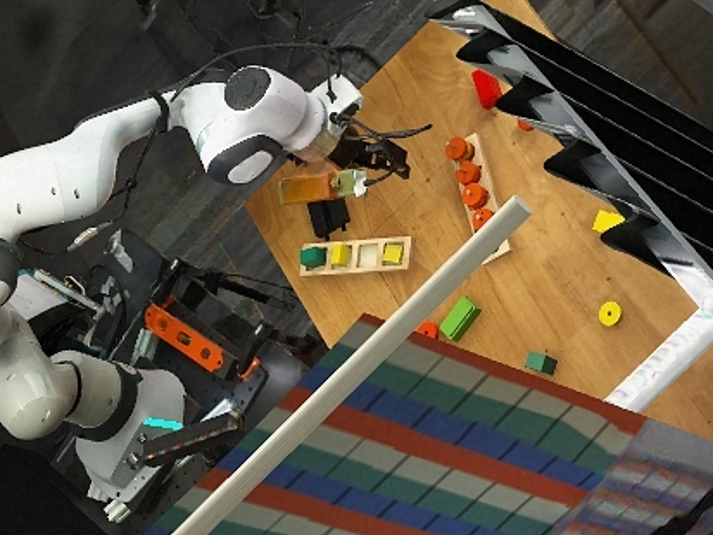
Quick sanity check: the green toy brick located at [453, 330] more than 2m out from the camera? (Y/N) Y
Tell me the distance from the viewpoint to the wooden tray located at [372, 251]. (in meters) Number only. 3.78
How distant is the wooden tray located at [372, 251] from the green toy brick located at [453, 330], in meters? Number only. 0.23
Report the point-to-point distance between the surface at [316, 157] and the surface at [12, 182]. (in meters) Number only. 0.44
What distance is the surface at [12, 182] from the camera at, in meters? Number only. 3.23
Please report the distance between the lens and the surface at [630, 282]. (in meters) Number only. 3.49
